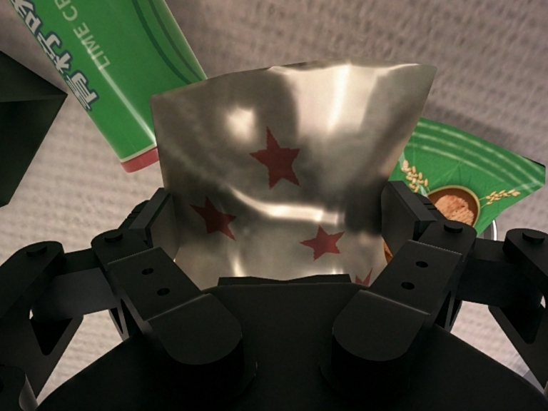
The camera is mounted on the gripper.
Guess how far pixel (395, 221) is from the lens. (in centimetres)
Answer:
About 13.0 centimetres
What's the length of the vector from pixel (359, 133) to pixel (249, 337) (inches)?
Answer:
About 2.8 inches
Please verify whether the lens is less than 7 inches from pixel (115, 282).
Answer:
Yes
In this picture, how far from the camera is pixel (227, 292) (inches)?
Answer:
About 3.3 inches
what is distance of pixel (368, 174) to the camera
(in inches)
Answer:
About 4.7 inches
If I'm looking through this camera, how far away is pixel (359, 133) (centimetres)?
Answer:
About 11.5 centimetres
